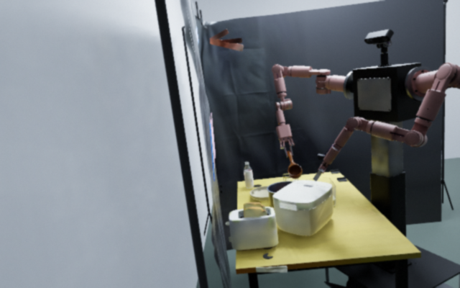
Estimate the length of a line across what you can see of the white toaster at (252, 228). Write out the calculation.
Physical size ≈ 21.8 cm
Opposite edges: (230, 231), (276, 226)
Size in pixels = √((276 - 230)² + (231 - 226)²) = 46 px
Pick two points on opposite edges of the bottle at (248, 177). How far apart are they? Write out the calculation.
Physical size ≈ 19.2 cm
Opposite edges: (246, 162), (250, 188)
Size in pixels = √((250 - 246)² + (188 - 162)²) = 26 px
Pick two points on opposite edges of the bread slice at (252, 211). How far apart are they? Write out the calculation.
Physical size ≈ 10.3 cm
Opposite edges: (243, 212), (265, 210)
Size in pixels = √((265 - 243)² + (212 - 210)²) = 22 px
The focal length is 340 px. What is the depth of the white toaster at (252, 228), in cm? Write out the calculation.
Distance = focal length · physical size / size in pixels = 340 · 21.8 / 46 = 161.1 cm
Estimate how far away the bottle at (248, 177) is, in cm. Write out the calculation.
Distance = focal length · physical size / size in pixels = 340 · 19.2 / 26 = 251.1 cm
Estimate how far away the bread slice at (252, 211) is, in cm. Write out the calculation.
Distance = focal length · physical size / size in pixels = 340 · 10.3 / 22 = 159.2 cm
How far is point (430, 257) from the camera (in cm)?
208.8
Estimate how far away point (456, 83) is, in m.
1.428
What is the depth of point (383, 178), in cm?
191.1
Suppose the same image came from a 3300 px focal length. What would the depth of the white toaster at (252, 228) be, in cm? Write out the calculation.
Distance = focal length · physical size / size in pixels = 3300 · 21.8 / 46 = 1563.9 cm
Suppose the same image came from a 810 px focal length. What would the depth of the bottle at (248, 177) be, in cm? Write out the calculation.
Distance = focal length · physical size / size in pixels = 810 · 19.2 / 26 = 598.2 cm
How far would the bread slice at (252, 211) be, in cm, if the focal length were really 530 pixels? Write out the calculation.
Distance = focal length · physical size / size in pixels = 530 · 10.3 / 22 = 248.1 cm
